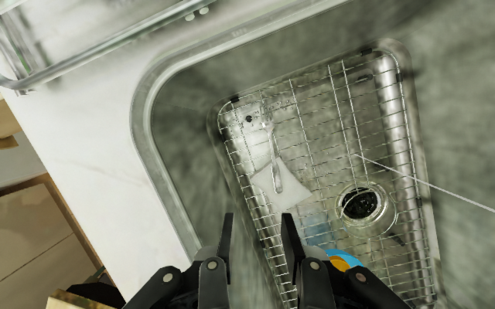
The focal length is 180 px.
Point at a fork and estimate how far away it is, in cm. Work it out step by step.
Location: (270, 123)
Edge pixels: (267, 121), (279, 193)
Apparent span = sqrt((279 - 267)^2 + (193 - 121)^2) = 73 px
Actual span: about 14.3 cm
Distance = focal length * actual span / apparent span = 180 * 14.3 / 73 = 35.3 cm
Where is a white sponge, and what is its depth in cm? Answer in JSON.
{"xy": [286, 199], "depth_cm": 37.7}
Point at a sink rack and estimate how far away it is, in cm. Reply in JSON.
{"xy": [363, 77], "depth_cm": 34.9}
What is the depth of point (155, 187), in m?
0.168
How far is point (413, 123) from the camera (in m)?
0.355
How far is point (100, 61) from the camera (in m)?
0.143
